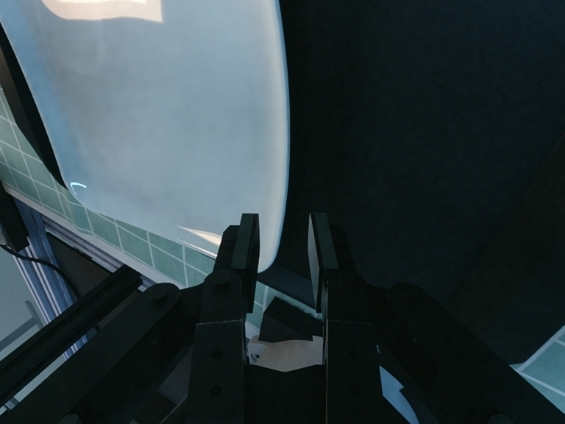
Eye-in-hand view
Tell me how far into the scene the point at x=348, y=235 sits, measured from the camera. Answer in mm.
Seen from the camera, the point at x=348, y=235 lies at a depth of 240 millimetres.

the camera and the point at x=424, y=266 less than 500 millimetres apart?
Yes

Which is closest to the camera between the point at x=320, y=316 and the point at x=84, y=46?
When the point at x=320, y=316 and the point at x=84, y=46 are compared by distance to the camera, the closer is the point at x=84, y=46.

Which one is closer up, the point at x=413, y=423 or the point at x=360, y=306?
The nearer to the camera, of the point at x=413, y=423 and the point at x=360, y=306, is the point at x=360, y=306.

